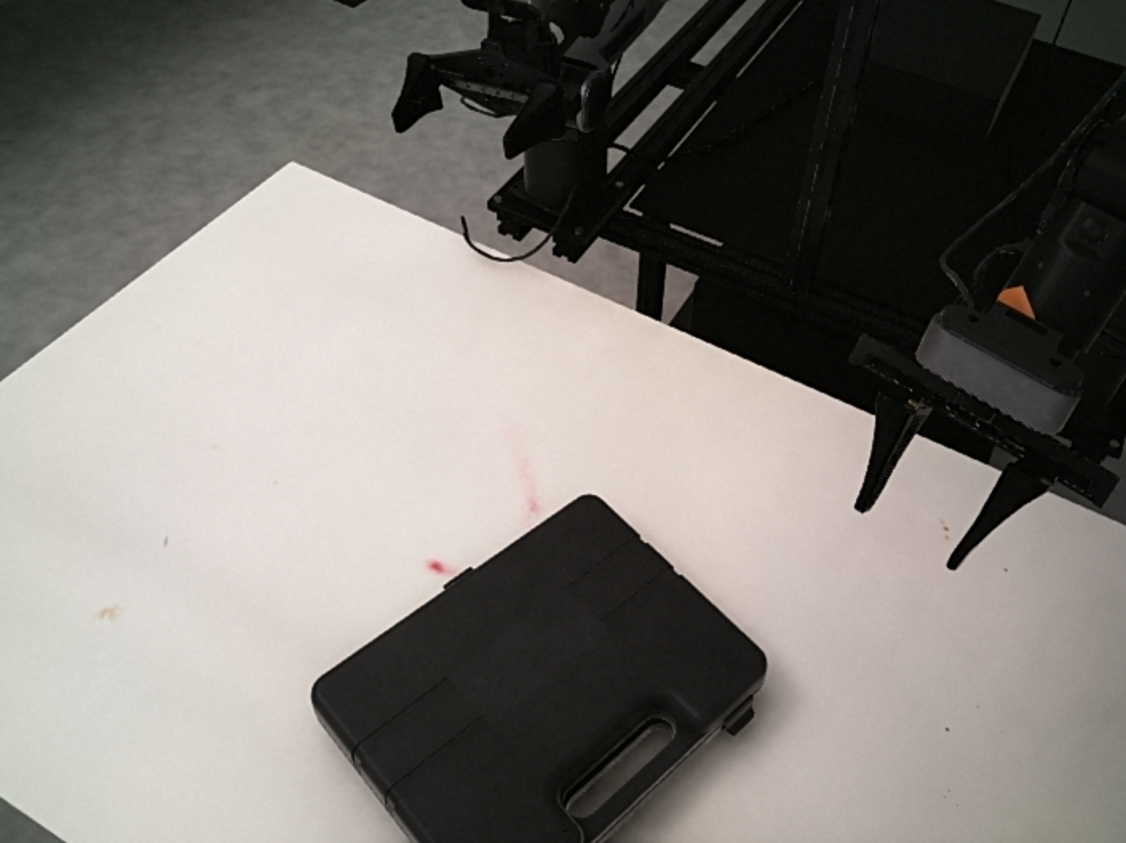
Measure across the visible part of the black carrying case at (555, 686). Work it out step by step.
Real size ≈ 26.9 cm
Opposite edges: (389, 814), (691, 584)
Size in the image = √((691 − 389)² + (814 − 584)²) = 380 px
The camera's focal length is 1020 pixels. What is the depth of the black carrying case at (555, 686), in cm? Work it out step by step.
Depth = focal length × real size ÷ size in the image = 1020 × 26.9 ÷ 380 = 72.2 cm
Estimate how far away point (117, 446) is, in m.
0.90
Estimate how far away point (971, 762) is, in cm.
78.3
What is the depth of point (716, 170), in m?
1.27
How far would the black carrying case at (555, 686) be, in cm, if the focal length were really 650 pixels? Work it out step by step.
Depth = focal length × real size ÷ size in the image = 650 × 26.9 ÷ 380 = 46.0 cm
